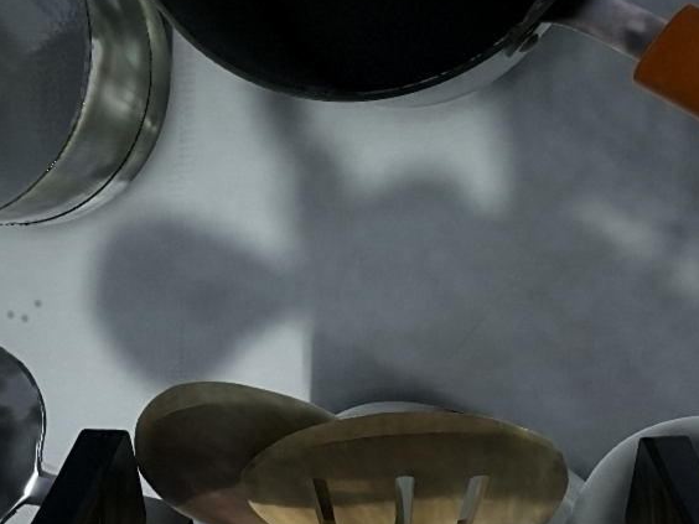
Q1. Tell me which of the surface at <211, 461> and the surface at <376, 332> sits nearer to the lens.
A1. the surface at <211, 461>

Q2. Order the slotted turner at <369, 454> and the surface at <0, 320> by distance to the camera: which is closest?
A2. the slotted turner at <369, 454>

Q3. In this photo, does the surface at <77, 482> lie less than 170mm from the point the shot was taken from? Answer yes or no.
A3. yes

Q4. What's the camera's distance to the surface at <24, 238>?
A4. 413mm

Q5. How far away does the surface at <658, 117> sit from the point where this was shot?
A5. 331mm

